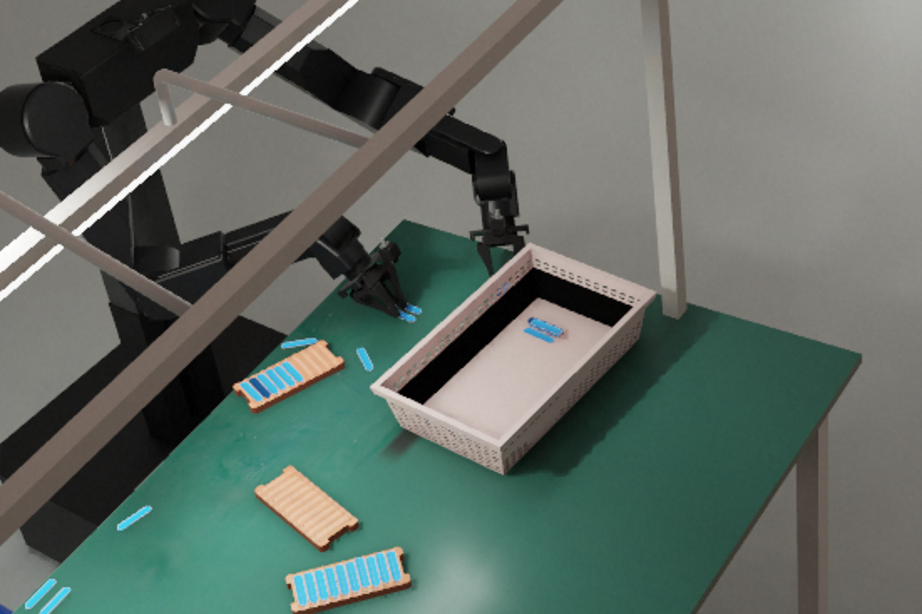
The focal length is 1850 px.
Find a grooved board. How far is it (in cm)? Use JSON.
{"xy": [310, 367], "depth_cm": 309.8}
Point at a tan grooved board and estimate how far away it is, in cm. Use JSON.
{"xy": [308, 511], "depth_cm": 283.8}
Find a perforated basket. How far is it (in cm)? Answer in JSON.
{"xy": [450, 397], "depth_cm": 301.8}
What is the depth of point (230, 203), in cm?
473.8
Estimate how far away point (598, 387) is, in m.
3.00
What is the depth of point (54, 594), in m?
2.78
